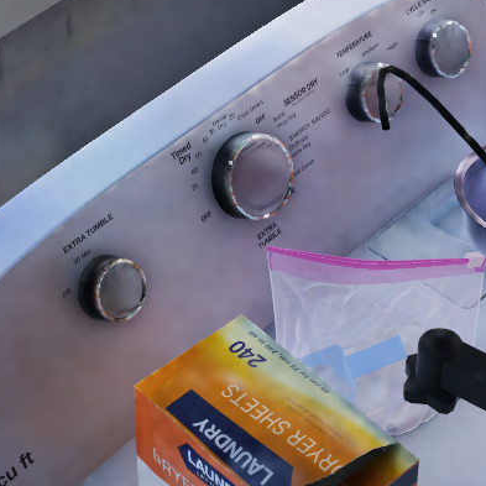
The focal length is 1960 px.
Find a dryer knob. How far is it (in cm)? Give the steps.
Pixel: (106, 289)
Edge pixels: (78, 288), (145, 288)
Apparent span = 145 − 78 = 67 px
True span ≈ 5.2 cm
Distance = focal length × true span / apparent span = 1960 × 5.2 / 67 = 152.1 cm
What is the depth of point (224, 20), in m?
1.95
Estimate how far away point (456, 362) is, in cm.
102.1
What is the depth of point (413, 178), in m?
1.69
